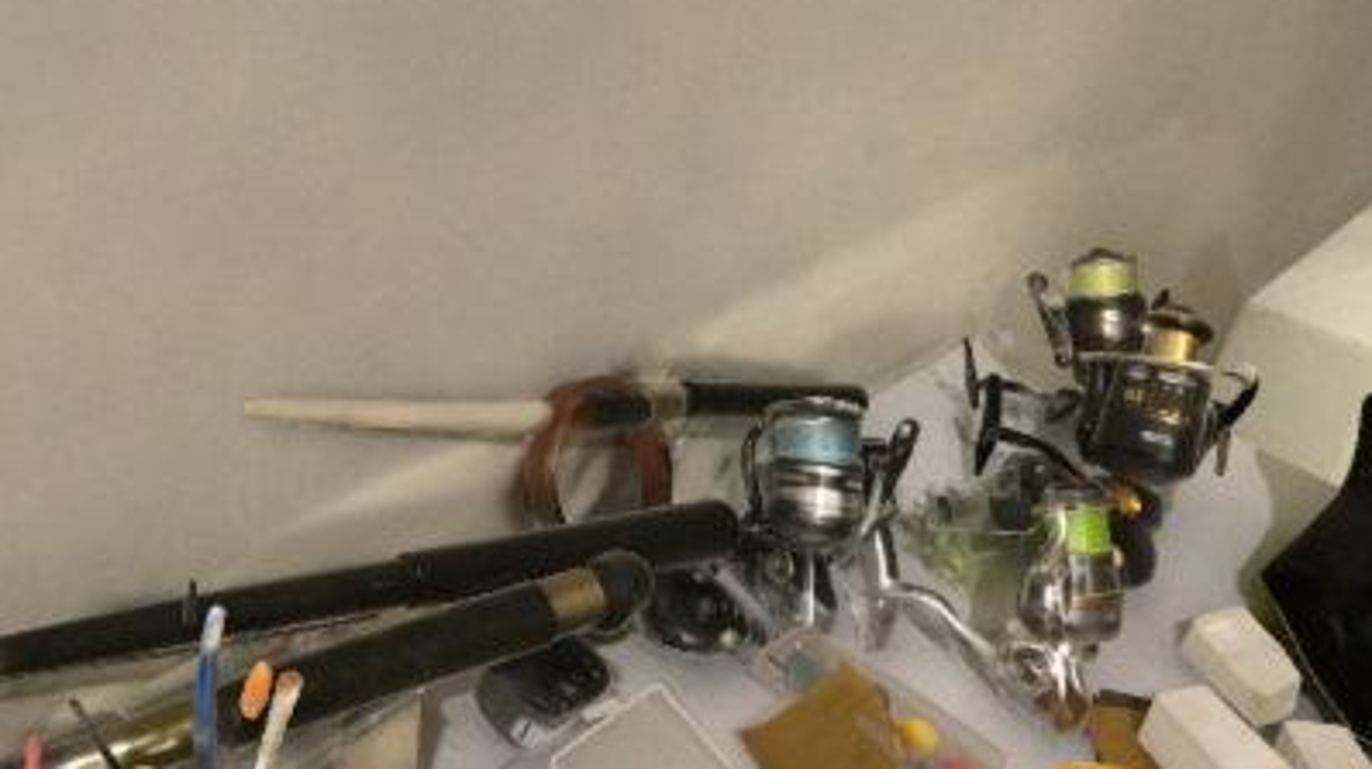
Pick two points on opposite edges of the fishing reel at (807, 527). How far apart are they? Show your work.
Real span ≈ 11.0 cm
Edge pixels: (783, 620), (841, 400)
Span in the image = √((841 − 783)² + (620 − 400)²) = 228 px
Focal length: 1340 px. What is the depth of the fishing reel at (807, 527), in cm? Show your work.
Depth = focal length × real span ÷ span in the image = 1340 × 11.0 ÷ 228 = 64.6 cm
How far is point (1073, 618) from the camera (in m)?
0.620
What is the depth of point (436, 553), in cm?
52.7
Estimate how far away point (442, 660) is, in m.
0.475
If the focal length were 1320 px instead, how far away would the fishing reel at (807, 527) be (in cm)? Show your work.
Depth = focal length × real span ÷ span in the image = 1320 × 11.0 ÷ 228 = 63.7 cm
